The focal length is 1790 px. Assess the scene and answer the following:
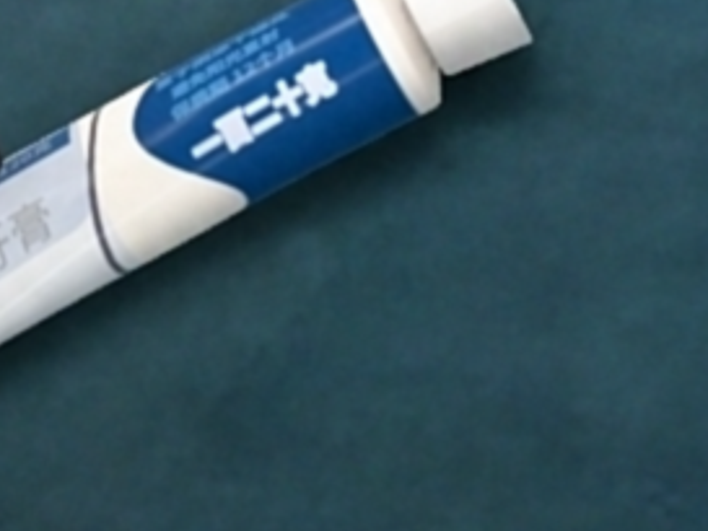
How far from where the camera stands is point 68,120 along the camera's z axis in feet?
1.467

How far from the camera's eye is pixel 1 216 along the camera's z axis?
413 mm

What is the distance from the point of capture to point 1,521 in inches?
16.11

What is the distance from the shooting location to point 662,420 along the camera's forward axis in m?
0.380

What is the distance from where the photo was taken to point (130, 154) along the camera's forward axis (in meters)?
0.404

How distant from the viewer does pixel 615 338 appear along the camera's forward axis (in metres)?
0.390

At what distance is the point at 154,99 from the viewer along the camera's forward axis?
1.337 ft

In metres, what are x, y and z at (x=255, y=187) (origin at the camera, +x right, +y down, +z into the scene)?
(-0.022, -0.018, 0.405)

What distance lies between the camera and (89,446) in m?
0.411

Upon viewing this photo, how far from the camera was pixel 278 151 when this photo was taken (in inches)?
15.72
